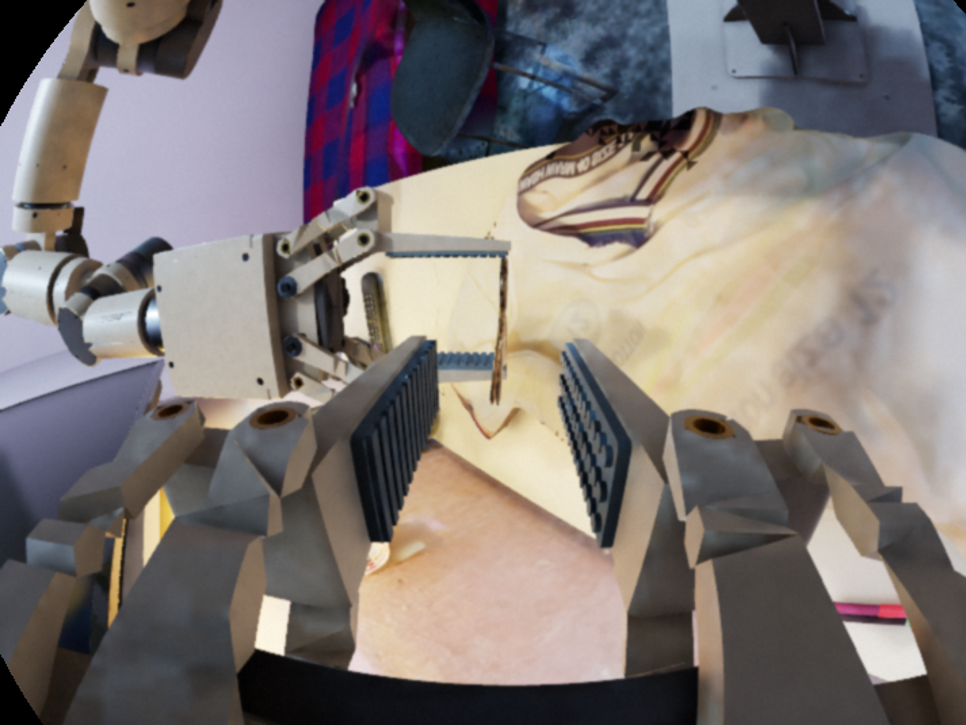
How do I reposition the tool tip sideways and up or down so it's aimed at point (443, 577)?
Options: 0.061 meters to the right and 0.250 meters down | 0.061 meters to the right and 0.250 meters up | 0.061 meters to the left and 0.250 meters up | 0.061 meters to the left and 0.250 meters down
0.061 meters to the left and 0.250 meters down
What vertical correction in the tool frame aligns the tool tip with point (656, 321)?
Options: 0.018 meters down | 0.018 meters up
0.018 meters down
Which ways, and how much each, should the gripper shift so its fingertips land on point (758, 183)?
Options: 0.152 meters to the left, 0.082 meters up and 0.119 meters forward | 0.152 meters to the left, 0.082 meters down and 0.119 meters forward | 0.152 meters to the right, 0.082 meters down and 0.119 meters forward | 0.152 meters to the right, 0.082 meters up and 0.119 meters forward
0.152 meters to the right, 0.082 meters up and 0.119 meters forward
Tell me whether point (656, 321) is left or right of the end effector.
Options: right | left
right
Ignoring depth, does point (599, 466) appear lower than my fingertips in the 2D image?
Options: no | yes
yes
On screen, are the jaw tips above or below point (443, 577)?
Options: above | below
above
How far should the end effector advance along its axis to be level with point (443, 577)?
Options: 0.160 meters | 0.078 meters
0.160 meters
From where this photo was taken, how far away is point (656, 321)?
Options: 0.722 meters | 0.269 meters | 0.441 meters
0.269 meters
